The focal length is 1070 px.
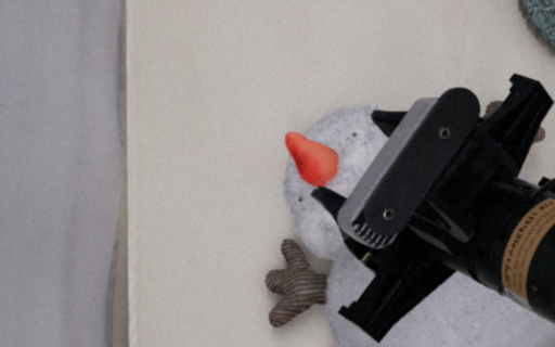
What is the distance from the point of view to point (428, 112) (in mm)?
495

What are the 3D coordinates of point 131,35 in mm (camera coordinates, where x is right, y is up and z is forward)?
(-107, 101, 785)

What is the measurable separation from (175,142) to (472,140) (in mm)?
314

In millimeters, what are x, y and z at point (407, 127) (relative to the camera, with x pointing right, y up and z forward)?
(61, 22, 503)

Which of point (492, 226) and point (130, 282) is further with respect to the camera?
point (130, 282)

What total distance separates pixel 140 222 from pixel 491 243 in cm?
31.2

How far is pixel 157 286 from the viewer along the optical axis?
0.744m

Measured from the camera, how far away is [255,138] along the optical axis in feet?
2.500

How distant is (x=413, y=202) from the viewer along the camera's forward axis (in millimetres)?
493

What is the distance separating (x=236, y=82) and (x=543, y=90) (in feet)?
0.854

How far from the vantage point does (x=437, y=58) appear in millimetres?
765

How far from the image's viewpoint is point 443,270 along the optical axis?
1.912ft

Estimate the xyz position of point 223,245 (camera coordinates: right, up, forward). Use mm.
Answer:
(-37, -50, 747)

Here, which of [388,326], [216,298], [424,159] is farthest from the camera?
[216,298]

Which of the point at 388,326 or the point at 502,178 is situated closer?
the point at 502,178

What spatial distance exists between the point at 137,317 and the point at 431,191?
312 millimetres

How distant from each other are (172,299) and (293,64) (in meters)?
0.188

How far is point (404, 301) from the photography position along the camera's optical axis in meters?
0.574

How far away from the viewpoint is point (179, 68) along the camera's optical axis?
2.550ft

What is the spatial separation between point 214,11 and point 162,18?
0.127 feet

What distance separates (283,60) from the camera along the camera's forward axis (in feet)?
2.536

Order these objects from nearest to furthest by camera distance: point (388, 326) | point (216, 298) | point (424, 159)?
point (424, 159)
point (388, 326)
point (216, 298)

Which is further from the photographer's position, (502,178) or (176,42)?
(176,42)
